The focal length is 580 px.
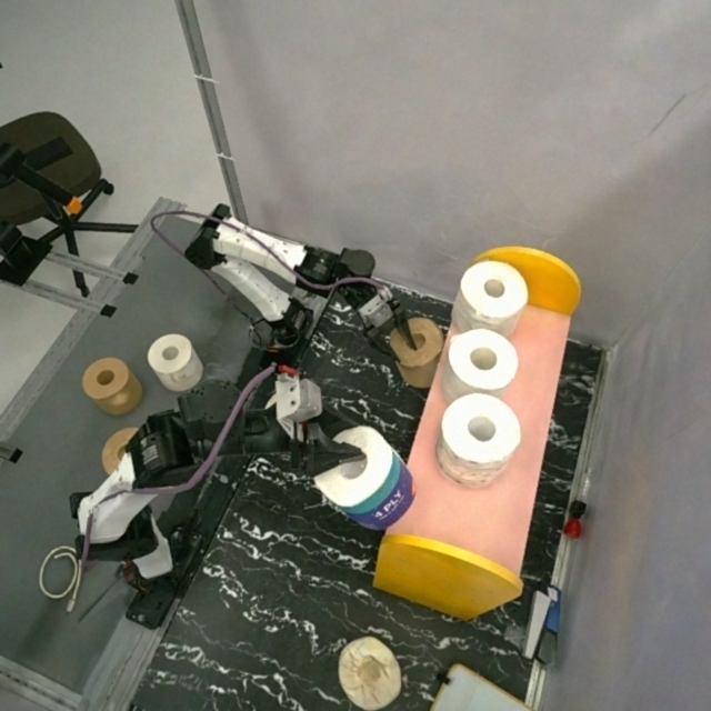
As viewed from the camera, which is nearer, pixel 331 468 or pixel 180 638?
pixel 331 468

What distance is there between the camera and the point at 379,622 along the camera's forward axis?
1.182 meters

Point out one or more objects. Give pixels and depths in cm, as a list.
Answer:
- cream wrapped paper roll (371, 674): 104.3 cm
- white roll (174, 358): 136.0 cm

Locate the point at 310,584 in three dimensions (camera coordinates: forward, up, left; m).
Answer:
(1.217, -0.479, 0.094)

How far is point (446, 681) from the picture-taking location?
1102mm

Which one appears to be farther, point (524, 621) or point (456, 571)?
point (524, 621)

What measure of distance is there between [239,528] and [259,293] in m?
0.516

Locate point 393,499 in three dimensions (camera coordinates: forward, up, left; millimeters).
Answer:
(782, -193, -51)

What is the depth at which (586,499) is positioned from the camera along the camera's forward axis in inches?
51.03

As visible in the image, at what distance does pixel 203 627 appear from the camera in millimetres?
1180

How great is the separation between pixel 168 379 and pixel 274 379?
0.253 meters

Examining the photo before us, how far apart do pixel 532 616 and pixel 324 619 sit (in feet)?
1.367

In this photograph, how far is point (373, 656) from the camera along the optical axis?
41.04 inches

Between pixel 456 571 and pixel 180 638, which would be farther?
pixel 180 638

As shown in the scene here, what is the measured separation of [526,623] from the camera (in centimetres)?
117.9

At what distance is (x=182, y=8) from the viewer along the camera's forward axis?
1158mm

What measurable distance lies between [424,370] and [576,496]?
1.601 feet

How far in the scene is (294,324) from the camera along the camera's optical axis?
135.2 cm
